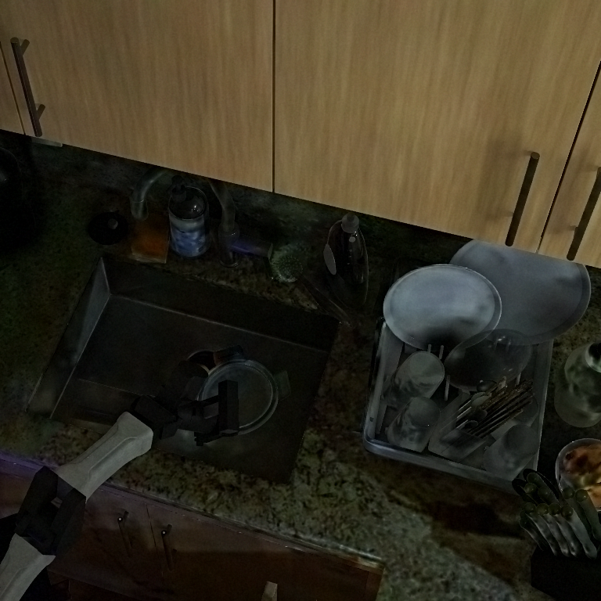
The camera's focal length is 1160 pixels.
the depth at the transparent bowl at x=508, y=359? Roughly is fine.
2.1 m
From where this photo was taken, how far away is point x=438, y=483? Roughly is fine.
2.1 m
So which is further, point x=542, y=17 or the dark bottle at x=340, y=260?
the dark bottle at x=340, y=260
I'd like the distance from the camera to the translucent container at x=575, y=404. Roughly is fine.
2.1 m
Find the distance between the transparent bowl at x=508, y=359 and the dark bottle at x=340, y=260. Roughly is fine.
0.4 m
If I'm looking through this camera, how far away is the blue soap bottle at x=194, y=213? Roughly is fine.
2.3 m
